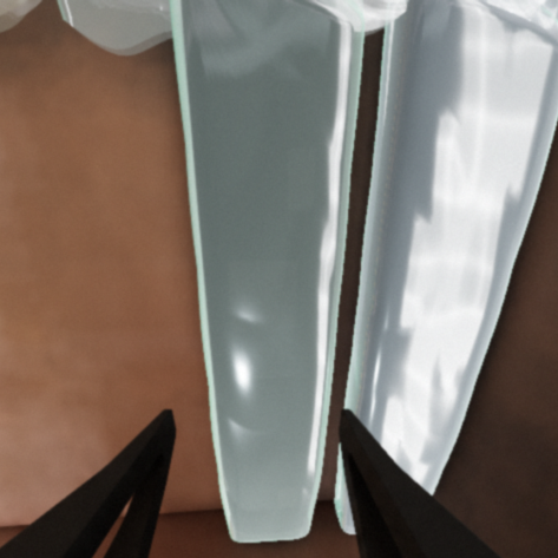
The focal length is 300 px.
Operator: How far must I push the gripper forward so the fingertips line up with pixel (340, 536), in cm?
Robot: Approximately 1.4 cm
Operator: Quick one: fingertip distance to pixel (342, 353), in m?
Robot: Approximately 0.061 m
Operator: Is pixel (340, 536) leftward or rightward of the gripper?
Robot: Right
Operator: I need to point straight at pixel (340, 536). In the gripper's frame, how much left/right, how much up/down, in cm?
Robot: Right by 4.9 cm, then down by 12.3 cm
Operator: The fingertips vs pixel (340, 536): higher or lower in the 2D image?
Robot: Higher
